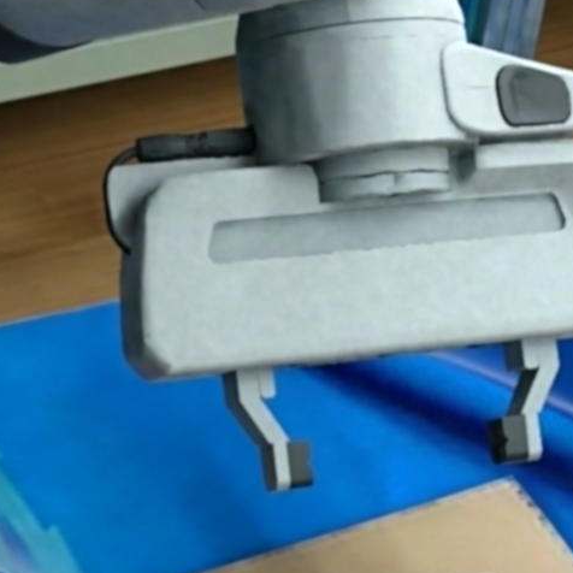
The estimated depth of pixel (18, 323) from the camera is 1.40 m.
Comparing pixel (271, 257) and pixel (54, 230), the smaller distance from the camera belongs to pixel (271, 257).
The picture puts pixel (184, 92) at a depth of 2.91 m.
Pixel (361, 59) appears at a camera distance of 1.17 m.
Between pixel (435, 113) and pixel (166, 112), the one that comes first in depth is pixel (435, 113).
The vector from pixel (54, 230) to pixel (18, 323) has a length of 1.32 m.
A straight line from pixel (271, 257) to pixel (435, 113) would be 0.08 m long.
